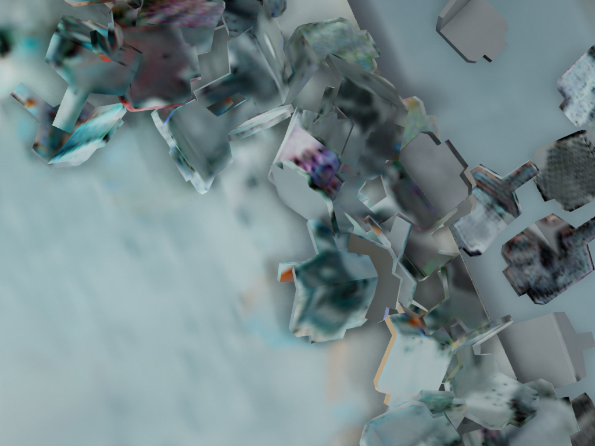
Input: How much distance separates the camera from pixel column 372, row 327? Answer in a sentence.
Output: From where the picture was taken, pixel column 372, row 327 is about 356 mm away.
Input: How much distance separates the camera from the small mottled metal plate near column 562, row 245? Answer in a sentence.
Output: From where the picture was taken, the small mottled metal plate near column 562, row 245 is about 399 mm away.
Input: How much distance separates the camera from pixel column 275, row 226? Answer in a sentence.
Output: From where the picture was taken, pixel column 275, row 226 is about 355 mm away.
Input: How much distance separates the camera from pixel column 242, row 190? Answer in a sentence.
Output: From where the picture was taken, pixel column 242, row 190 is about 354 mm away.
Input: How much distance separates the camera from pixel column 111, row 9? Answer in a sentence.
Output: From where the picture was taken, pixel column 111, row 9 is about 341 mm away.
